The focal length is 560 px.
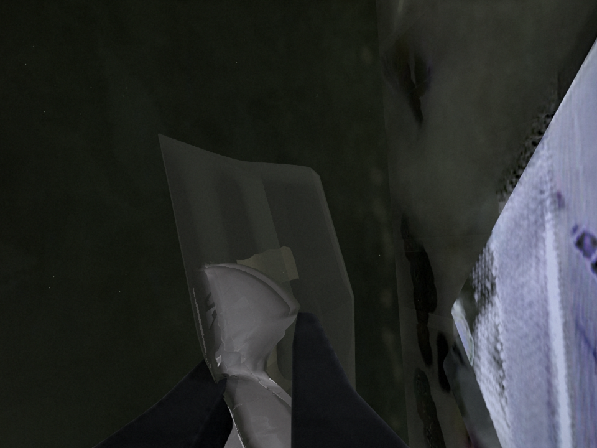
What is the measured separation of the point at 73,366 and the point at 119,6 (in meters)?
0.197

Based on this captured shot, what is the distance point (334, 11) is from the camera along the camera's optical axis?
0.343 meters

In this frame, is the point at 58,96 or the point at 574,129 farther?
the point at 58,96

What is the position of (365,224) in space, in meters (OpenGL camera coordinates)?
(0.041, -0.001, -0.341)

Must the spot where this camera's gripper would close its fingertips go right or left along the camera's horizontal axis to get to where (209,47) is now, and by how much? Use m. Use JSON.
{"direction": "left", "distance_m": 0.047}

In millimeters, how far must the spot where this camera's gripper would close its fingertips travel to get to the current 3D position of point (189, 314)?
218

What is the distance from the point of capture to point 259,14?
0.333 m

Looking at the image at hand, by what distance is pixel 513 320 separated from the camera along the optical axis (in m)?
0.197

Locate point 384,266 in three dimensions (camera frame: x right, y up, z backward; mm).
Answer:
(53, -26, -342)

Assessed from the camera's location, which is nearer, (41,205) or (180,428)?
(180,428)

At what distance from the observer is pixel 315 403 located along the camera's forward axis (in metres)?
0.065

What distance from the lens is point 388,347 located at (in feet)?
1.116

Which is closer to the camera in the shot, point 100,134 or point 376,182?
point 100,134

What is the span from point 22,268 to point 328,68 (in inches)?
7.99

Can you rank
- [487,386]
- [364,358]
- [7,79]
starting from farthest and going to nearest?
[364,358], [7,79], [487,386]

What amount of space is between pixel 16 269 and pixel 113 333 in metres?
0.059

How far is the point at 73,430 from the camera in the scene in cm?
30.2

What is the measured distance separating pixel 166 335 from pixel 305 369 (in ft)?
0.829

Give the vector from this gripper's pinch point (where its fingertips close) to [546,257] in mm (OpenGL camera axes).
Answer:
(83, 12, -68)

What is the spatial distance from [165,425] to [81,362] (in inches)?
10.31

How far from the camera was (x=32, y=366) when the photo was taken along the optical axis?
299mm

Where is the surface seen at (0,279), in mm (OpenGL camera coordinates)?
(-153, -29, -298)

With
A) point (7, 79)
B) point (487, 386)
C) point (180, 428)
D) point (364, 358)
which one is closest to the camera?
point (180, 428)

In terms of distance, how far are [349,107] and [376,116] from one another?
0.018 metres

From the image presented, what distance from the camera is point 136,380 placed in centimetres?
30.9

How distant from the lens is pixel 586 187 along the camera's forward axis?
156 mm

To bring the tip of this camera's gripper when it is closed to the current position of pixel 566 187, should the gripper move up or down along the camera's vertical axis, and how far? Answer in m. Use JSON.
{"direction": "up", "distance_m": 0.034}
